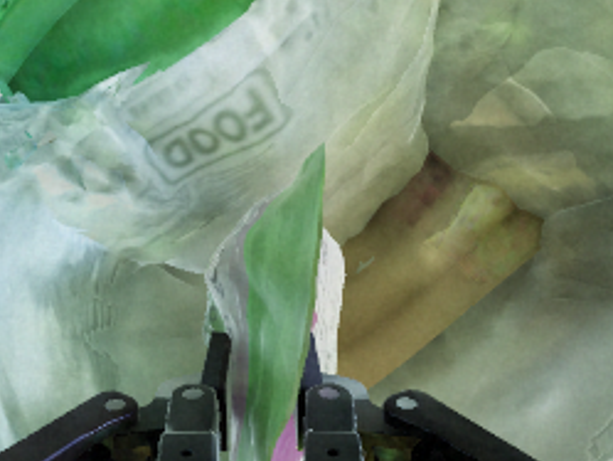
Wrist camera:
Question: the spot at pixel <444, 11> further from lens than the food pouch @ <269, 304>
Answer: yes

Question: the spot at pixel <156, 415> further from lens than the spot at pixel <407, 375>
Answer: no

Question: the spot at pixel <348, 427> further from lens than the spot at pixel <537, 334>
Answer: no

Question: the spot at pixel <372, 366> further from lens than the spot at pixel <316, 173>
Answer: yes

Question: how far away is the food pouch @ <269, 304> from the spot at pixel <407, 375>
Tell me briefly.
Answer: ~208 millimeters

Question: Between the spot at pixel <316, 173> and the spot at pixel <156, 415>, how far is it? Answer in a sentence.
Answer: My estimate is 72 millimeters.

